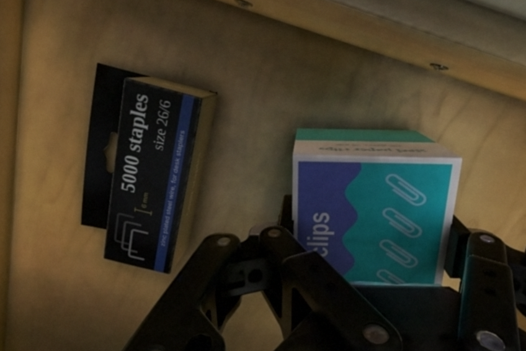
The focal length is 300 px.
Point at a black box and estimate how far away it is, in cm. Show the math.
Position in the image: (139, 217)
Opposite edges: (121, 262), (157, 78)
Size in pixels = sqrt((157 - 121)^2 + (262 - 78)^2) = 187 px
Real size ≈ 11.1 cm
Depth = focal length * real size / size in pixels = 300 * 11.1 / 187 = 17.8 cm
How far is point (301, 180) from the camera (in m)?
0.126
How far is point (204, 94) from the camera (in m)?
0.166
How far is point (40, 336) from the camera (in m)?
0.232
